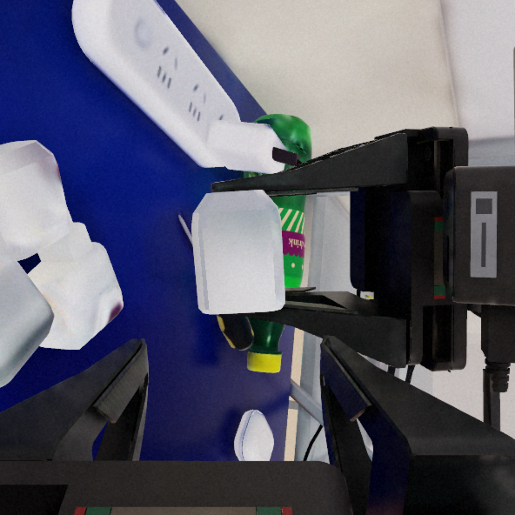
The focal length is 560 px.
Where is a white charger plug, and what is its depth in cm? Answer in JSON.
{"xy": [250, 150], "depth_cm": 40.4}
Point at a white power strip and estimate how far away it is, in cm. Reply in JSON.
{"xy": [161, 63], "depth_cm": 36.3}
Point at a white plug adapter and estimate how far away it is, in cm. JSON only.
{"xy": [4, 320], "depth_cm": 24.0}
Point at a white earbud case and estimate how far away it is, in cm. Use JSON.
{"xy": [254, 428], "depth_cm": 51.5}
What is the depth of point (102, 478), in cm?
9.2
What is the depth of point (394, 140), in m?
0.22
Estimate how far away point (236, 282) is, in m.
0.21
